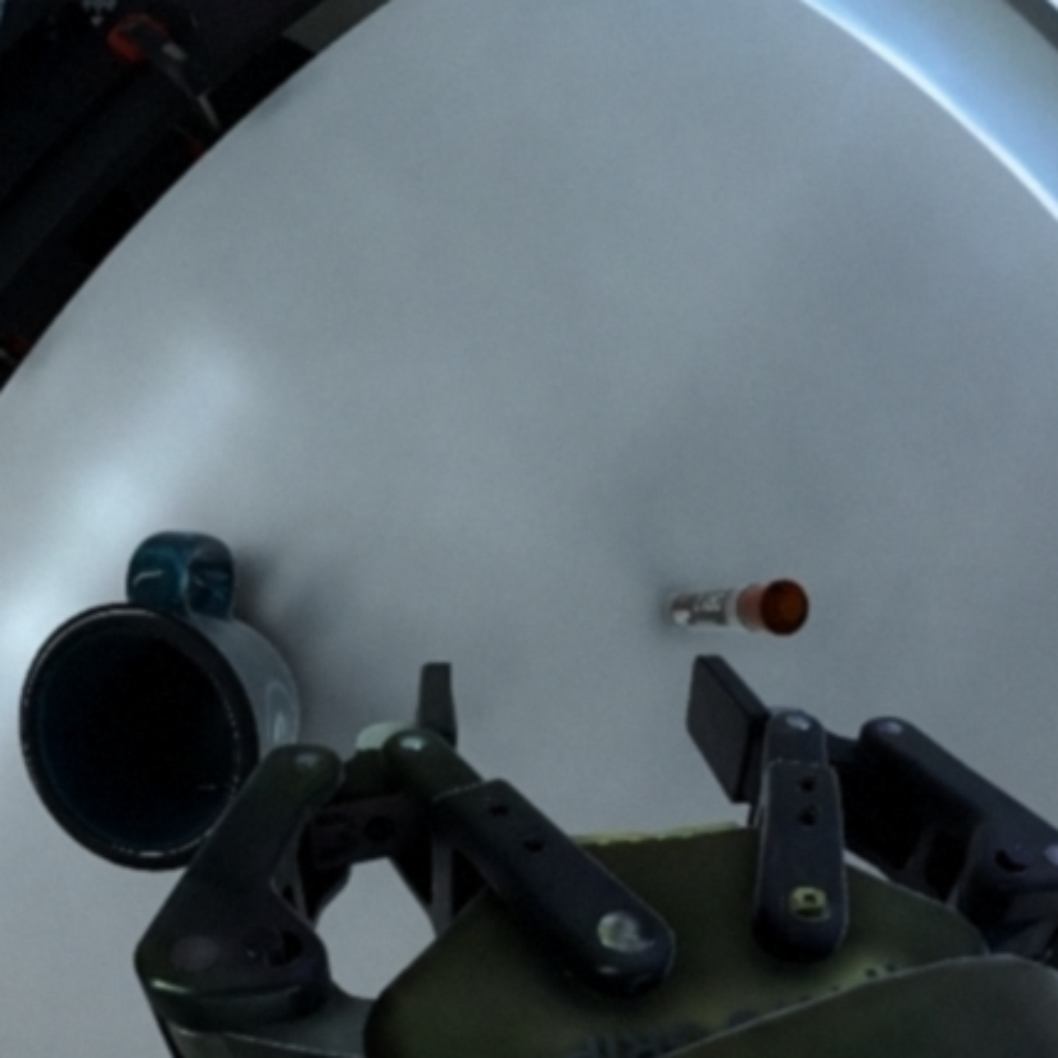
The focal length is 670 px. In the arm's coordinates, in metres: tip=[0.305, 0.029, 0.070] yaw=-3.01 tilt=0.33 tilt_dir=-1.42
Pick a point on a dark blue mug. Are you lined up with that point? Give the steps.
Dark blue mug: pixel (154, 676)
Going straight down, the gripper lands at: (514, 649)
Offset right in the picture ≈ -0.174 m
Offset up in the picture ≈ -0.014 m
Picture right, in the arm's axes = (cos(yaw), sin(yaw)) = (cos(-3.01), sin(-3.01)) = (-0.991, -0.131)
Picture up, in the arm's axes = (-sin(yaw), cos(yaw)) = (0.131, -0.991)
Move = offset right × picture right + offset up × picture up = -0.174 × (-0.991, -0.131) + (-0.014) × (0.131, -0.991) = (0.171, 0.037) m
Target = tip + move = (0.305, 0.029) + (0.171, 0.037) = (0.476, 0.066) m
Distance to move = √(0.171² + 0.037²) = 0.175 m
Lined up (within 0.02 m)? 0.175 ≥ 0.02, so no
